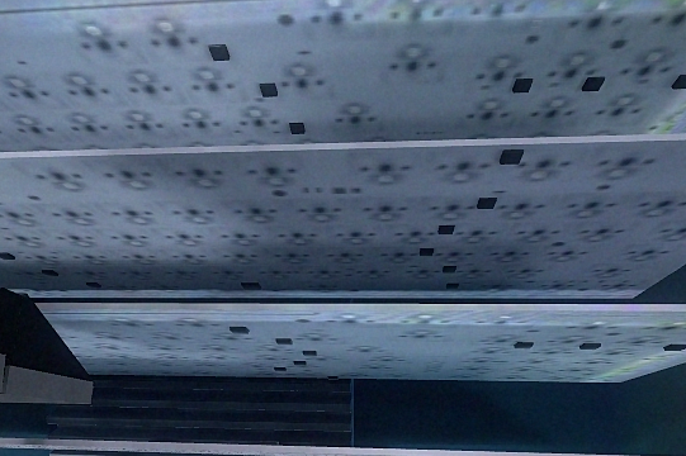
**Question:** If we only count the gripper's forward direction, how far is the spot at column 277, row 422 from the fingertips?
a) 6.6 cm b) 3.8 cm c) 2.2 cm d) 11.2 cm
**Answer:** d

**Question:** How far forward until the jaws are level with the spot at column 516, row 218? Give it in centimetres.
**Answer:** 1.3 cm

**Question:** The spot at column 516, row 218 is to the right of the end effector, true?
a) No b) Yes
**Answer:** b

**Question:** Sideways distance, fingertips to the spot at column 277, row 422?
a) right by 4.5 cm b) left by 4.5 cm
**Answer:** a

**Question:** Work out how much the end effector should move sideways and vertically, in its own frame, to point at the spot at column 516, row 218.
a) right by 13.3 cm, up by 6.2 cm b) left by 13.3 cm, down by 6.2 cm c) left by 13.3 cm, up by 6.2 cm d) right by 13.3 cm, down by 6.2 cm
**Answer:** a

